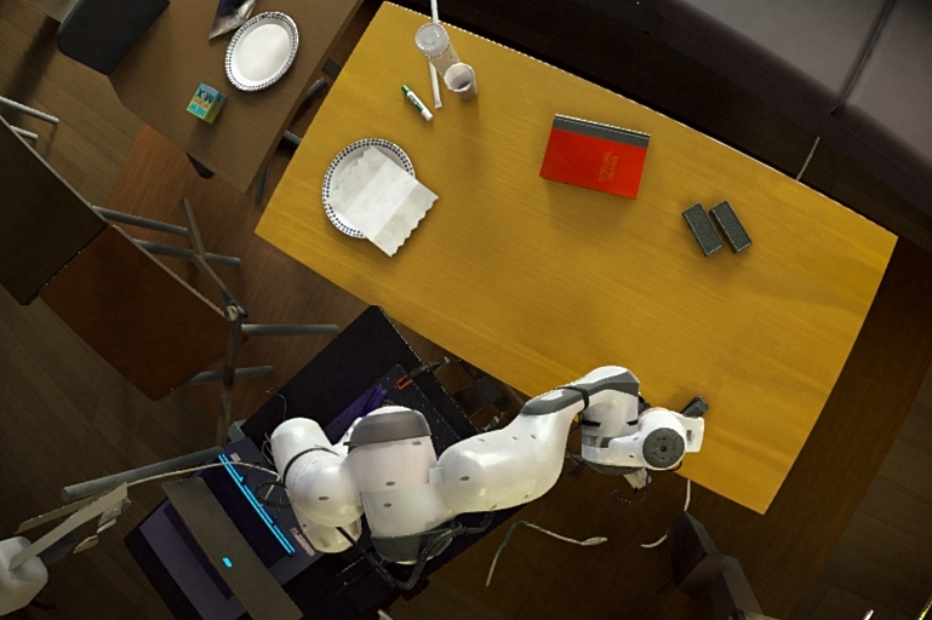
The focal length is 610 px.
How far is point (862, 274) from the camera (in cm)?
131.3
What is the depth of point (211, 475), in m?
1.30
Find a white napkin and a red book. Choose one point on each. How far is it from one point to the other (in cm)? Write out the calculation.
White napkin: pixel (379, 194), depth ≈ 155.7 cm
Red book: pixel (607, 153), depth ≈ 142.1 cm
Offset in the image plane ≈ 57.2 cm
Depth offset = 155.7 - 142.1 = 13.6 cm
Straight-line distance = √(offset in the image plane² + depth offset²) = √(57.2² + 13.6²) = 58.8 cm
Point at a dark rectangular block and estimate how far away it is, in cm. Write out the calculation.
Pixel: (708, 247)
Opposite edges: (690, 207), (715, 251)
Size in the image = √((715 - 690)² + (251 - 207)²) = 51 px
Physical size ≈ 11.9 cm
Distance from the camera = focal length · physical size / size in the image = 610 · 11.9 / 51 = 142.3 cm
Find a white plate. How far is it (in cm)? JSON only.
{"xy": [344, 225], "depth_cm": 155.8}
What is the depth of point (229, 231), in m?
2.48
